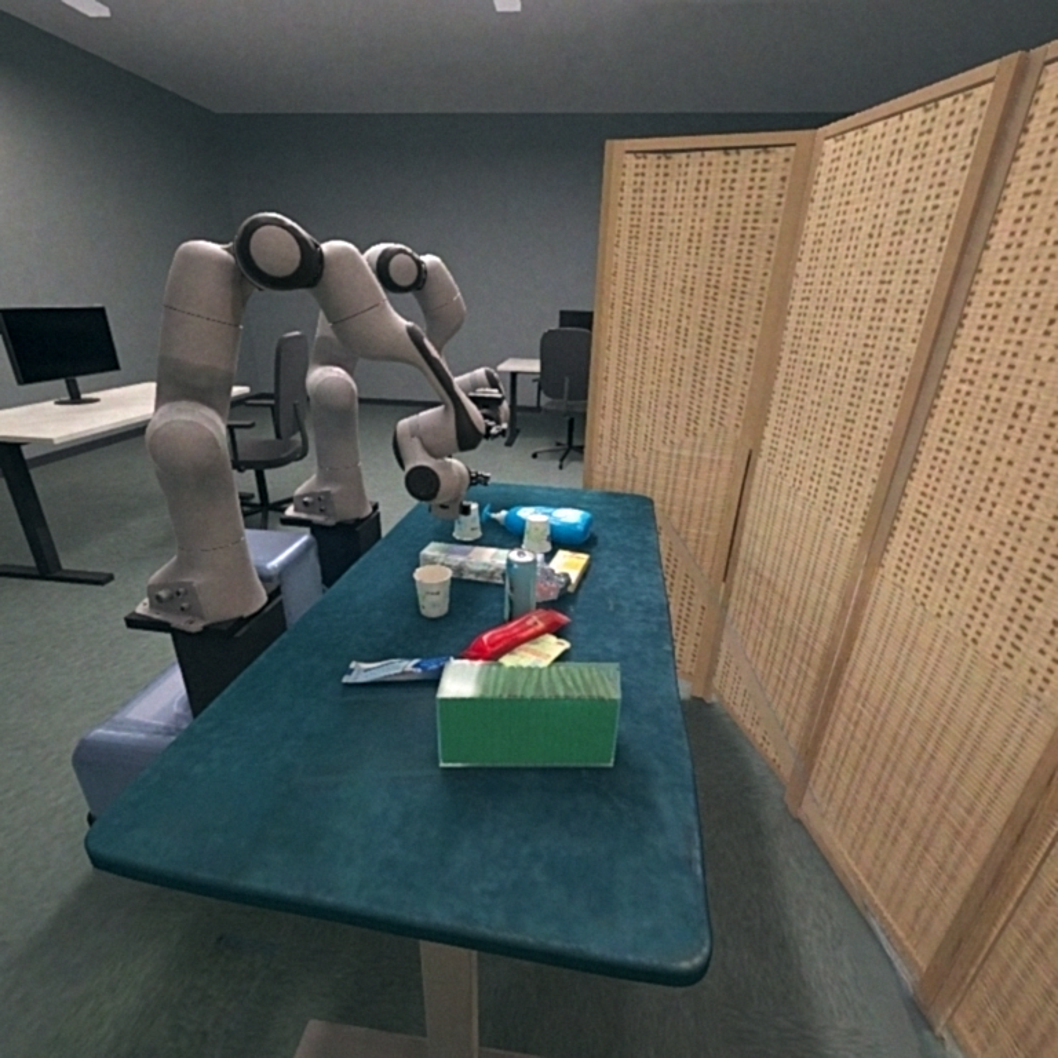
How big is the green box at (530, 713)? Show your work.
Physical size ≈ 23.2 cm
Endpoints: (437, 713), (619, 713)
Size in the image = 619 − 437 = 182 px
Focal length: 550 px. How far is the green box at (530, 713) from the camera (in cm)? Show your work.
Distance from the camera = focal length × physical size ÷ size in the image = 550 × 23.2 ÷ 182 = 70.1 cm
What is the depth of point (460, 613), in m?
1.080
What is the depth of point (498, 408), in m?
1.516
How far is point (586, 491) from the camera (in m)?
1.782
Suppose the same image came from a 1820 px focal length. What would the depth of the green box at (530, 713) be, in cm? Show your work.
Distance from the camera = focal length × physical size ÷ size in the image = 1820 × 23.2 ÷ 182 = 232.0 cm
